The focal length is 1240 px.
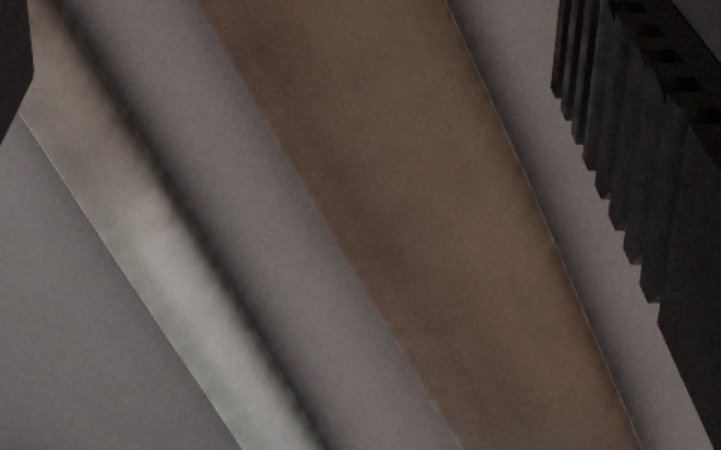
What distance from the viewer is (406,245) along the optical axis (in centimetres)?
17.0

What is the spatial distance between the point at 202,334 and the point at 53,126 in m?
0.040

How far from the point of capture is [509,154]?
0.536ft

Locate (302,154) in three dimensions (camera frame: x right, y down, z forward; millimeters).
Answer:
(-8, -9, 162)

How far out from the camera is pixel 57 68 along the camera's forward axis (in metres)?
0.154

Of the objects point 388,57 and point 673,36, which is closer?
point 673,36

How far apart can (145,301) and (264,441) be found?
32 mm

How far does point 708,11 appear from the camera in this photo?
7.7 centimetres

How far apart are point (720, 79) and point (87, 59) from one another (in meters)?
0.106

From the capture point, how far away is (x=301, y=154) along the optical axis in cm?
16.2

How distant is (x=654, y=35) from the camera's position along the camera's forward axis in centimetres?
7.6

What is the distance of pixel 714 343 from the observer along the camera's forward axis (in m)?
0.060

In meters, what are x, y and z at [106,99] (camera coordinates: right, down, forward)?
(-0.033, -0.016, 0.160)

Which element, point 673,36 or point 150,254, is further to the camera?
point 150,254

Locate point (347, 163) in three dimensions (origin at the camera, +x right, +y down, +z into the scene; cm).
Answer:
(-0.2, -0.8, 16.2)

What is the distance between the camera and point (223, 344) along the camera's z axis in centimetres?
18.2

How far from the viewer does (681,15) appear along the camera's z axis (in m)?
0.077

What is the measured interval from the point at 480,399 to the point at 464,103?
0.168 feet
